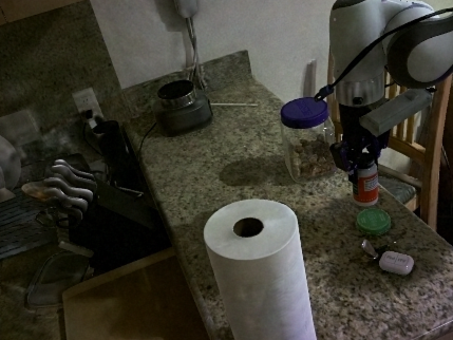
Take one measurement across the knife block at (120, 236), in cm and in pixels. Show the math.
Physical size ≈ 20.9 cm
Opposite edges: (82, 216), (153, 253)
Size in pixels = √((153 - 82)² + (253 - 216)²) = 80 px
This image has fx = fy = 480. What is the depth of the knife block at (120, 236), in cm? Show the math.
Distance from the camera = focal length × physical size / size in pixels = 480 × 20.9 / 80 = 125.4 cm
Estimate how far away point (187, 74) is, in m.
1.670
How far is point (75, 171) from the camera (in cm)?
115.3
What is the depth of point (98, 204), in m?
1.122
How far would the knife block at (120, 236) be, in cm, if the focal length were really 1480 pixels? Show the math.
Distance from the camera = focal length × physical size / size in pixels = 1480 × 20.9 / 80 = 386.6 cm
